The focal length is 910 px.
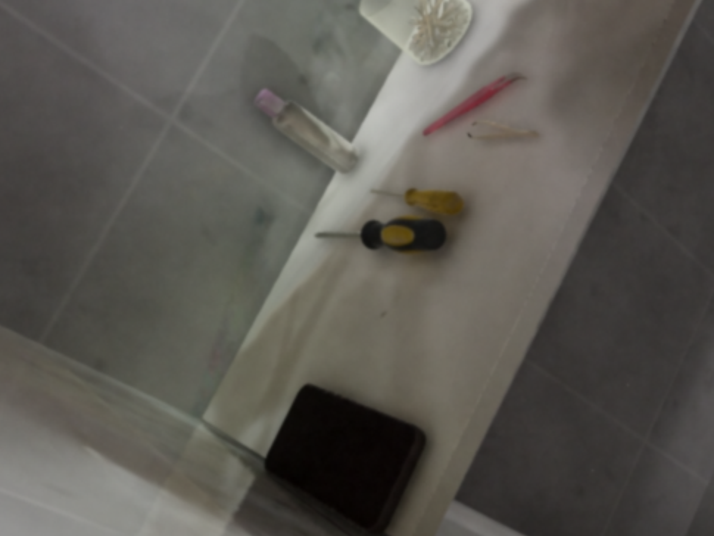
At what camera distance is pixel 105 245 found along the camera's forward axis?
2.633ft

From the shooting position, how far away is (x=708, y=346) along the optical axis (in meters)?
1.288

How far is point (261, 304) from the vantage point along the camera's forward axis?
0.894 m

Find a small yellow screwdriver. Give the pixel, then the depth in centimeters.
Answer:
(436, 201), 70.8 centimeters

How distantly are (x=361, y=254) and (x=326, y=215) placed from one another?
0.098 meters

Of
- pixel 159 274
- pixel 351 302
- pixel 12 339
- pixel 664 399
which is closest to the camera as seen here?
pixel 12 339

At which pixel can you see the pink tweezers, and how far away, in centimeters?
[474, 102], 76.7 centimeters

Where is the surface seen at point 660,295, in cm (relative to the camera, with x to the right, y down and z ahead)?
(40.7, 3.7, 121.5)

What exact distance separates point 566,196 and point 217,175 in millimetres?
357

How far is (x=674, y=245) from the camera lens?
3.991 feet

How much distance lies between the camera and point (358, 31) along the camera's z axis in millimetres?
908

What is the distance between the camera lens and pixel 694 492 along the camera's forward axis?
4.324ft

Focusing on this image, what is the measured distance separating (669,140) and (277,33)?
0.582 meters

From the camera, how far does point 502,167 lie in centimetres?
69.7

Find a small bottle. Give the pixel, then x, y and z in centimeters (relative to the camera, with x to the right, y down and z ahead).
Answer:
(330,153), at (-2.5, -10.8, 86.2)

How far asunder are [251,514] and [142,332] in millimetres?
366

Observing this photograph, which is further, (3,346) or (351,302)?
(351,302)

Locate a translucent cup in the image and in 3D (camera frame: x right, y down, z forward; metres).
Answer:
(415, 0), at (0.053, -0.239, 0.811)

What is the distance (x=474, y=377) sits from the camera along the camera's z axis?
605mm

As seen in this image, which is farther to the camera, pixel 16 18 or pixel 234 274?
pixel 234 274

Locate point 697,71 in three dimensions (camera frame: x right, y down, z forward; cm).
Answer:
(44.9, -26.0, 119.1)
